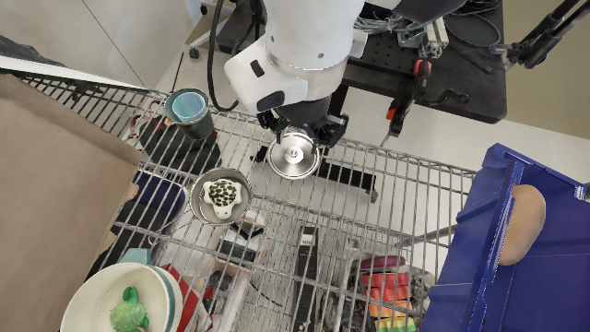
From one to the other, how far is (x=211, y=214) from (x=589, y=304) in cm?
49.2

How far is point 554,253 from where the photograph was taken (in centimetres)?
35.7

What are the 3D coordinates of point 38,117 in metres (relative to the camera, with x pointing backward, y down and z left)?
(-0.322, -0.062, 0.327)

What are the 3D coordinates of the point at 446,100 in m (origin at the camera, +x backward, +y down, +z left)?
(-0.490, -0.128, -0.294)

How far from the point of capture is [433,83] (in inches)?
19.94

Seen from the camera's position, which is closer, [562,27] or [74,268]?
[74,268]

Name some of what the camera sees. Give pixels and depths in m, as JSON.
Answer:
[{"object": "silver metal bowl", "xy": [195, 194], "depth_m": 0.418}, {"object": "light blue cup", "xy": [186, 107], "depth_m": 0.456}, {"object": "green toy", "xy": [130, 307], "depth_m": 0.334}, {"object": "white plush turtle", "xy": [228, 195], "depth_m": 0.407}]

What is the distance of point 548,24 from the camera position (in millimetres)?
457

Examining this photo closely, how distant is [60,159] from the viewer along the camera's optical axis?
34.5 cm

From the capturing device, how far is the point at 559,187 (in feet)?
1.298

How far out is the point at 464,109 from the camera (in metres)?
0.482

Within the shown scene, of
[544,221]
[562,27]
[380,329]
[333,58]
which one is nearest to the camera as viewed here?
[333,58]

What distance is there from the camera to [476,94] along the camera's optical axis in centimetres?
49.8

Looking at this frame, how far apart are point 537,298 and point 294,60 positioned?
435 millimetres

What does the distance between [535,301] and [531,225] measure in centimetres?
10.2

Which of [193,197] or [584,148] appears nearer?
[193,197]

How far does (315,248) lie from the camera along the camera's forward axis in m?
0.857

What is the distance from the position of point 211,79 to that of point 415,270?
2.918 feet
